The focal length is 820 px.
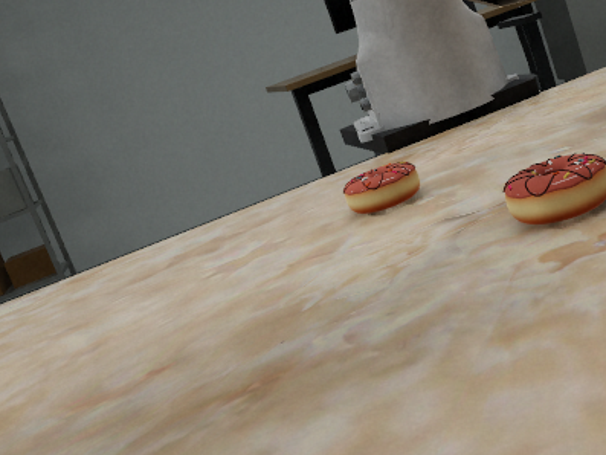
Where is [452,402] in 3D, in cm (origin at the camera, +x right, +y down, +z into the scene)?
(4.9, 5.7, 27.0)

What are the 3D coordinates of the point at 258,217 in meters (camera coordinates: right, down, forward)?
(-0.038, -0.009, 0.719)

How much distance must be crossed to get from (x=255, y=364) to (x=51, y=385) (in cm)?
14.6

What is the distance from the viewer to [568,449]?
220 mm

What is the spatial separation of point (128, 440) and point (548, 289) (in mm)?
181

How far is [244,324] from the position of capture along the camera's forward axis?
17.21 inches

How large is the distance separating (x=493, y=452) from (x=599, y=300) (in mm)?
96

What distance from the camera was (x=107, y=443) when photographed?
351 mm

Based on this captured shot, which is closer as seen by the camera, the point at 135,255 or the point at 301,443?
the point at 301,443

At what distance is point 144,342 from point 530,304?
0.780ft

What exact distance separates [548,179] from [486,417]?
0.181 m

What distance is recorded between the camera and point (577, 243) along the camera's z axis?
14.40 inches

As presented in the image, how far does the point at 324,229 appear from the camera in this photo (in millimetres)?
581

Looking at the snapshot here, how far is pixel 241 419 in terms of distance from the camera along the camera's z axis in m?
0.322

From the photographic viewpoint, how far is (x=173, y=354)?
1.420 ft

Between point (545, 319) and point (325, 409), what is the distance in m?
0.088

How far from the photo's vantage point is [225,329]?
0.442 m

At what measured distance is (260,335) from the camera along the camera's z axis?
41.1cm

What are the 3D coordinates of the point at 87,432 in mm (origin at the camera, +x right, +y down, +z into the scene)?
(-92, 88, 372)
